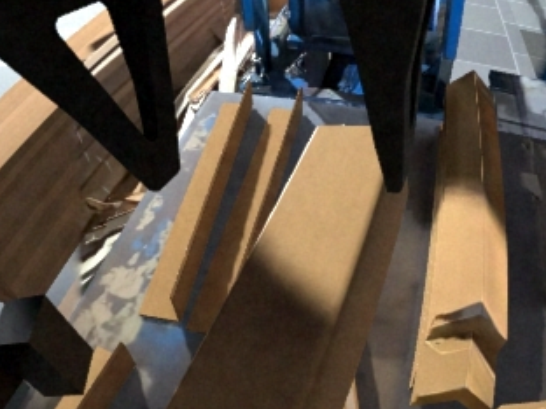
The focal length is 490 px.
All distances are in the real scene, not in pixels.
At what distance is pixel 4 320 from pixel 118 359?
0.798 ft

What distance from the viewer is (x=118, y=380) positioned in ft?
1.33

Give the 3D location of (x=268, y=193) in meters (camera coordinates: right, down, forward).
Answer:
(-0.005, -0.012, 0.530)

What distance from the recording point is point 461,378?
1.100 ft

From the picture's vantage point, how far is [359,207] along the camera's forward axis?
0.20m

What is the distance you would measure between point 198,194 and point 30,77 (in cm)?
48.0

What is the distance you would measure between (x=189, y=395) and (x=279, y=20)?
3.369ft

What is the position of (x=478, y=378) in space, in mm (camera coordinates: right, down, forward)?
(163, 135, 341)

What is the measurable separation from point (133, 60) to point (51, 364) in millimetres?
121

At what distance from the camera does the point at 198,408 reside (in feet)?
0.48

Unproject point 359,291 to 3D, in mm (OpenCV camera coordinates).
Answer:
(33, 33, 180)

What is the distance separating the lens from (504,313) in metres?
0.37

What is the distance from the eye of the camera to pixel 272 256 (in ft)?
0.62

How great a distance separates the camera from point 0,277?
5.225 feet

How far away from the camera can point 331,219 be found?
0.20 metres

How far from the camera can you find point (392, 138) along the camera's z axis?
99 mm

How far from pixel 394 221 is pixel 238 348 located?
107mm
